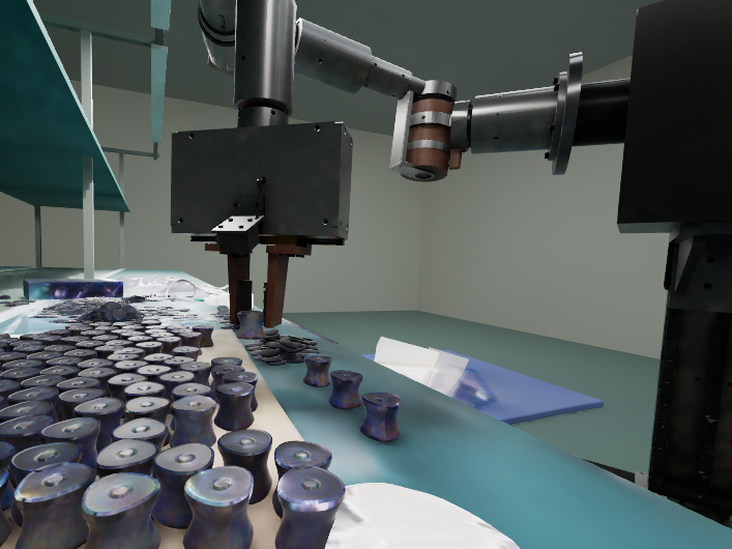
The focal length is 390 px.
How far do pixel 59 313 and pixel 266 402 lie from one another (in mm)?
512

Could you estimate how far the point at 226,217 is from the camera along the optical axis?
29.9cm

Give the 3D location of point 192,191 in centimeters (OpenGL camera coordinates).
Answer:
(-14.8, 6.8, -30.2)

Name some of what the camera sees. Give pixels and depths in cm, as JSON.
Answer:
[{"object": "dark knob", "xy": [60, 491], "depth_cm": 10.6}]

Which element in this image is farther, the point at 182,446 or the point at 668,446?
the point at 668,446

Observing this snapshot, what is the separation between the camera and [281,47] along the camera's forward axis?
300mm

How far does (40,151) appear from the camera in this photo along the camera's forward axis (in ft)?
3.84

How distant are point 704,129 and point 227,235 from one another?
591 mm

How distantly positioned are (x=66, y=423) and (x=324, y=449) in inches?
4.59

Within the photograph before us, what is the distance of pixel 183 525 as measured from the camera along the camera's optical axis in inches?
4.90

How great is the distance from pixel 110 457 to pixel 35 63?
0.85m

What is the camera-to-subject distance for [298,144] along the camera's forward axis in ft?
0.96

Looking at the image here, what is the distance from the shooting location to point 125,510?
0.336ft

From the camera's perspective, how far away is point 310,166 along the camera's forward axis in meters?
0.29

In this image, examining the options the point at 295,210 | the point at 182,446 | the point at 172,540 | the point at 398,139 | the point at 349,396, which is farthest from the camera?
the point at 398,139

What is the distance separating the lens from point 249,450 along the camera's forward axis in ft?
0.48

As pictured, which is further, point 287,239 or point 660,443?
point 660,443

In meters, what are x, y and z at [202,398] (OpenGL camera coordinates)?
(-0.092, -0.067, -0.196)
